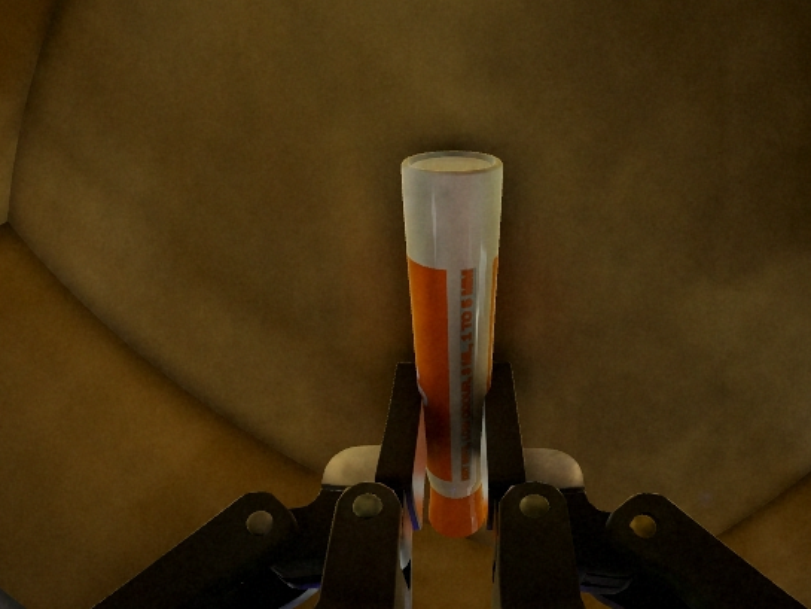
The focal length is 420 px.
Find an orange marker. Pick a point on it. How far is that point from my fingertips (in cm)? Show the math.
Where the fingertips would meet: pixel (455, 389), depth ≈ 10.8 cm
Orange marker: pixel (450, 384), depth ≈ 8.5 cm
Ahead = object depth − fingertip depth = 8.5 − 10.8 = -2.3 cm
Right of the fingertips ≈ -0.1 cm
Down from the fingertips ≈ -0.9 cm
Straight-line distance = √(ahead² + right² + down²) = √((-2.3)² + (-0.1)² + (-0.9)²) = 2.5 cm
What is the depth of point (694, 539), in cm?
5.1
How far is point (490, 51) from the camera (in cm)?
7.5
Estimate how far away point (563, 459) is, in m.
0.077
